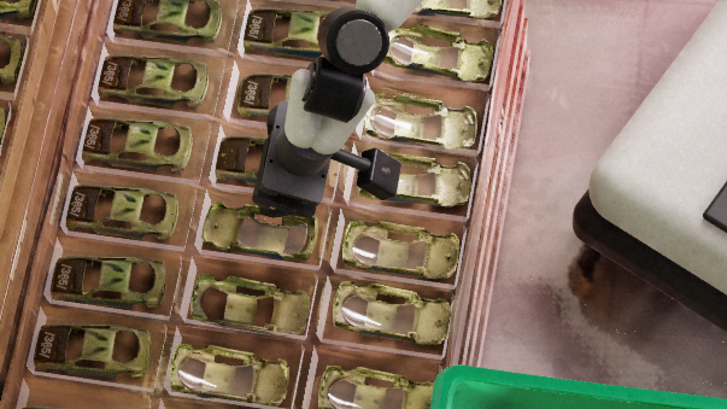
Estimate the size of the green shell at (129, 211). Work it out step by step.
True size ≈ 12.0 cm
Edge pixels: (68, 204), (177, 218)
Size in pixels = √((177 − 68)² + (218 − 204)²) = 110 px
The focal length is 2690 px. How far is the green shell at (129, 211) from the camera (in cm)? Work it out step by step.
Distance = focal length × true size ÷ size in pixels = 2690 × 12.0 ÷ 110 = 293.5 cm
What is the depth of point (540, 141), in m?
3.21
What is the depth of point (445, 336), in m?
2.85
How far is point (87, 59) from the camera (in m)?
2.99
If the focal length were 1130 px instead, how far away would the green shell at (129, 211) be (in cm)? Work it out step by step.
Distance = focal length × true size ÷ size in pixels = 1130 × 12.0 ÷ 110 = 123.3 cm
